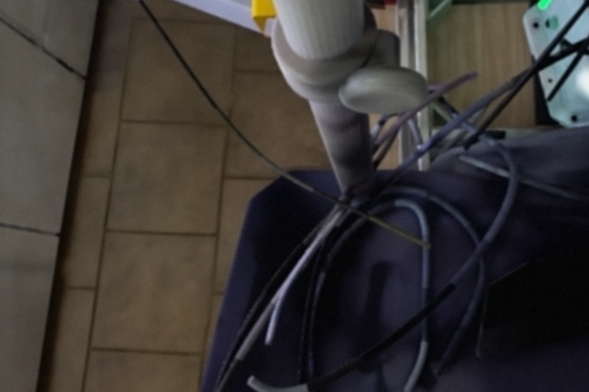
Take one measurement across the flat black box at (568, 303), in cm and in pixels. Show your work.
Real size ≈ 8.4 cm
Edges: (558, 258), (576, 337)
Apparent size = √((576 - 558)² + (337 - 258)²) = 81 px
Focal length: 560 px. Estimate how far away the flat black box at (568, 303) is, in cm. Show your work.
Depth = focal length · real size / apparent size = 560 · 8.4 / 81 = 58.1 cm
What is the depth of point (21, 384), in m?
1.36
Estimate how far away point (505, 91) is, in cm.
60.2
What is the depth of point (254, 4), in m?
0.29
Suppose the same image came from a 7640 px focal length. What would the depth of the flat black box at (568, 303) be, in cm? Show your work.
Depth = focal length · real size / apparent size = 7640 · 8.4 / 81 = 792.3 cm
